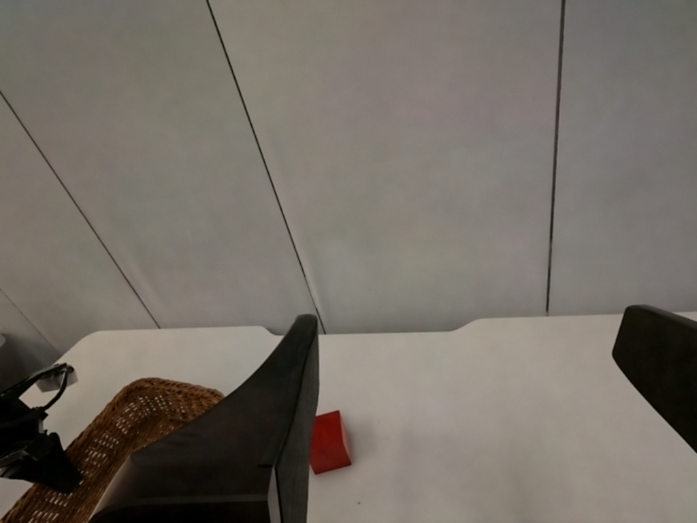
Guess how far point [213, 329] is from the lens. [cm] About 79.7 cm from the camera.
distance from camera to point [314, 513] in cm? Maybe 43.5 cm.
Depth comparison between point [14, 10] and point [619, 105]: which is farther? point [14, 10]
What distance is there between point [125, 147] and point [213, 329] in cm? About 39.4 cm.
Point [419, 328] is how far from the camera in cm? Around 68.4 cm.
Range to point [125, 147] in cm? Point [125, 147] sits about 59.9 cm away.
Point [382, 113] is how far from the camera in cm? I'd say 49.0 cm.
